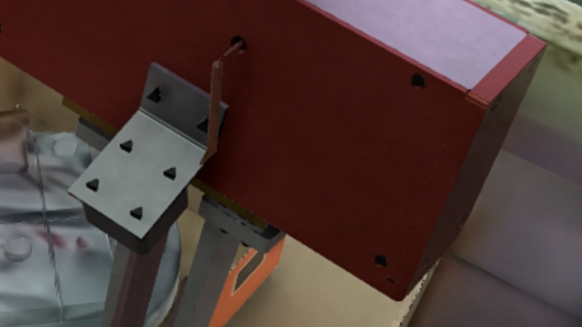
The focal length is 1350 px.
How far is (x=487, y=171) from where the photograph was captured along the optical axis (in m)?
0.40

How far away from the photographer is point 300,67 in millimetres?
366

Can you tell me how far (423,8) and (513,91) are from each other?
3.3 centimetres

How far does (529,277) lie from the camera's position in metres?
1.58

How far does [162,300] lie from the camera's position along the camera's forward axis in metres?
0.53

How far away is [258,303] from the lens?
0.57 meters

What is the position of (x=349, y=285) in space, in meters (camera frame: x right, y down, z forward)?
(0.025, 0.053, 0.586)

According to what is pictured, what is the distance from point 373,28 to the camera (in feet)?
1.17

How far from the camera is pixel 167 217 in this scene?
39.4cm

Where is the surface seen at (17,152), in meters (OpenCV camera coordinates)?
(-0.113, -0.005, 0.550)

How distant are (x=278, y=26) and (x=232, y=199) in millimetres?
62

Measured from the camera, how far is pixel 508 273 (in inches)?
62.51

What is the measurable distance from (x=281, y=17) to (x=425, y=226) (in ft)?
0.23

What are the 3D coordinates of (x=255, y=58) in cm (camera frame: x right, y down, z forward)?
(-1.0, -2.9, 37.2)

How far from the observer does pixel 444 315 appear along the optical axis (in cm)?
155.1

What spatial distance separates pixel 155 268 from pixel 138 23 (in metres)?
0.12
